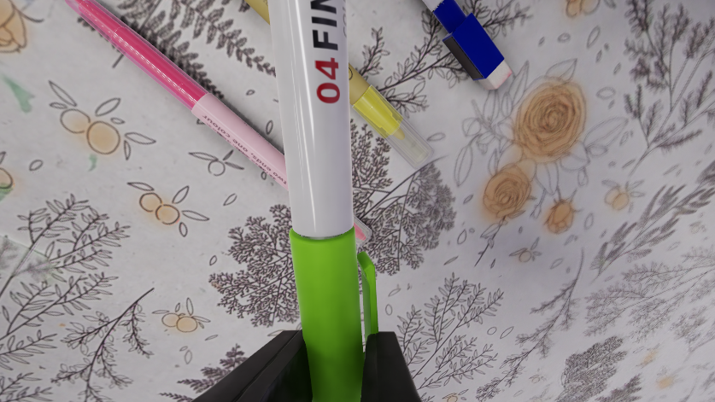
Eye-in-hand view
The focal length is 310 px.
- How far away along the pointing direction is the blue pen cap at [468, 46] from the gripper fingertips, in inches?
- About 2.4 in.
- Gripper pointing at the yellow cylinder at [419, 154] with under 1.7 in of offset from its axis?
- nope
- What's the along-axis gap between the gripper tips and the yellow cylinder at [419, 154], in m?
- 0.071 m ahead.
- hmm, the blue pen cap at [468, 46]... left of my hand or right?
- Right, as far as I can tell.
